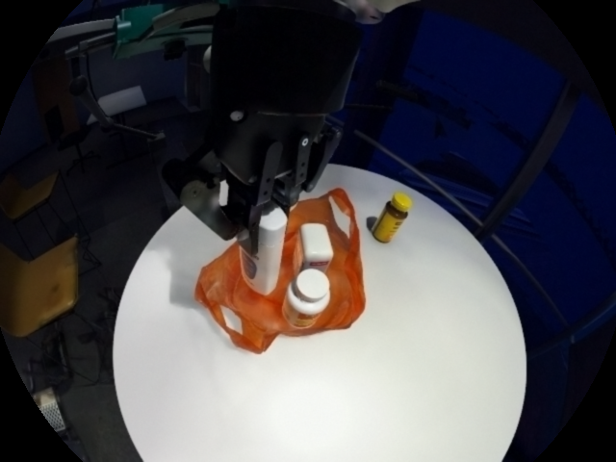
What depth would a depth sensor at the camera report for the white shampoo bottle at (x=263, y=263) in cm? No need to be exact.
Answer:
20
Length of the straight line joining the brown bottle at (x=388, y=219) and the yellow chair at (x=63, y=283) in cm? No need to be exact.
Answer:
115
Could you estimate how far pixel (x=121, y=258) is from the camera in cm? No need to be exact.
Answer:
131
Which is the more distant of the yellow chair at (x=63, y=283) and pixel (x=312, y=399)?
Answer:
yellow chair at (x=63, y=283)
